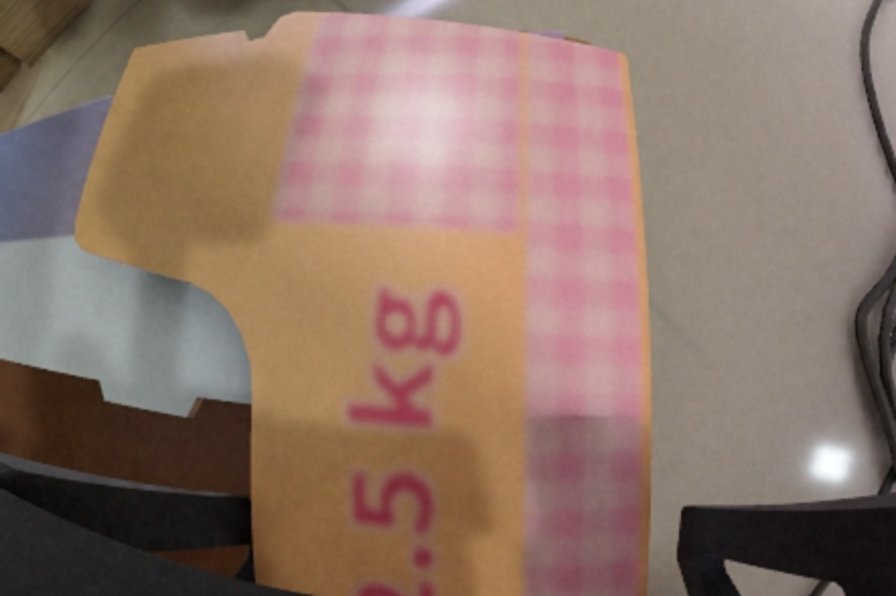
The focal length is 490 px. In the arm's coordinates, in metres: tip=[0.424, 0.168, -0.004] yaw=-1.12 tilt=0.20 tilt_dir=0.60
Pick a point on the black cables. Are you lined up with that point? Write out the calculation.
Black cables: at (894, 424)
Spot straight below the gripper: (503, 487)
Offset right in the image: about 0.161 m
Offset up in the image: about 0.012 m
Image right, in the arm's axes = (cos(yaw), sin(yaw)) = (cos(-1.12), sin(-1.12)) = (0.436, -0.900)
Image up, in the arm's axes = (-sin(yaw), cos(yaw)) = (0.900, 0.436)
Move = offset right * image right + offset up * image up = 0.161 * (0.436, -0.900) + 0.012 * (0.900, 0.436) = (0.081, -0.140) m
New position = tip + move = (0.424, 0.168) + (0.081, -0.140) = (0.505, 0.028) m
Distance to move = sqrt(0.081^2 + (-0.140)^2) = 0.162 m
Lined up (within 0.02 m)? 0.162 >= 0.02, so no
